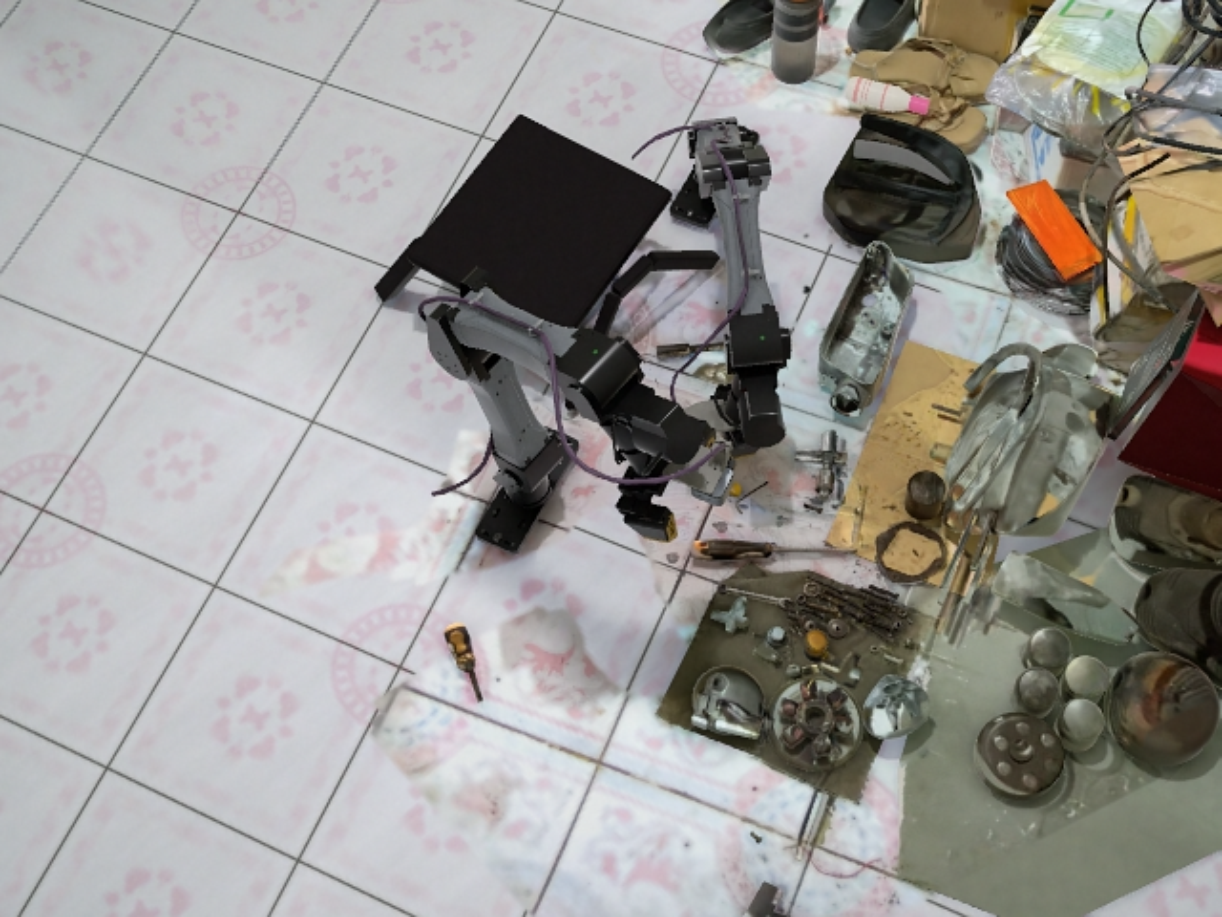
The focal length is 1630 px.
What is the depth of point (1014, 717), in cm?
211.3
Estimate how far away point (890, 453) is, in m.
2.34
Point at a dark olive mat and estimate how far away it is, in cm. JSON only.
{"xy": [850, 658], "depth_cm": 220.0}
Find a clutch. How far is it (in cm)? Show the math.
Position in the image: (1014, 738)
Edges: (977, 736), (1059, 777)
Span in the image = √((1059 - 977)² + (777 - 736)²) = 92 px
Real span ≈ 11.2 cm
Depth = focal length · real span / span in the image = 1630 · 11.2 / 92 = 198.4 cm
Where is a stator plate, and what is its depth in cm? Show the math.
Position in the image: (818, 740)
Edges: (814, 676), (814, 771)
Span in the image = 771 - 676 = 95 px
Real span ≈ 12.3 cm
Depth = focal length · real span / span in the image = 1630 · 12.3 / 95 = 211.0 cm
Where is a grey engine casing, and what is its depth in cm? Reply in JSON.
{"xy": [1024, 482], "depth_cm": 214.1}
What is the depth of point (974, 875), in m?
2.05
